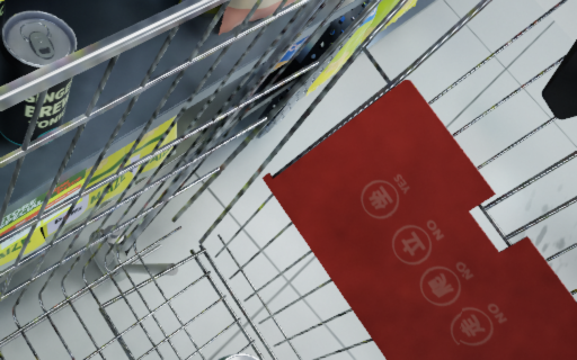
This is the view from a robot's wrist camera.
[INFO] less depth (the shopping cart near (x=354, y=194) vs the point at (x=543, y=254)): shopping cart near (x=354, y=194)
[INFO] d(the point at (x=407, y=294), the shopping cart near (x=354, y=194)) (mm): 93
[INFO] the point at (x=407, y=294) range from camera (mm): 456
[INFO] the point at (x=8, y=302) observed depth (mm): 921
[INFO] depth order the point at (x=23, y=98) vs the point at (x=212, y=199) - farther: point at (x=212, y=199)
[INFO] range to the point at (x=295, y=65) (mm): 1138
[INFO] the point at (x=97, y=223) range from camera (mm): 1044
[INFO] line length the point at (x=97, y=223) to the point at (x=23, y=98) (mm): 886
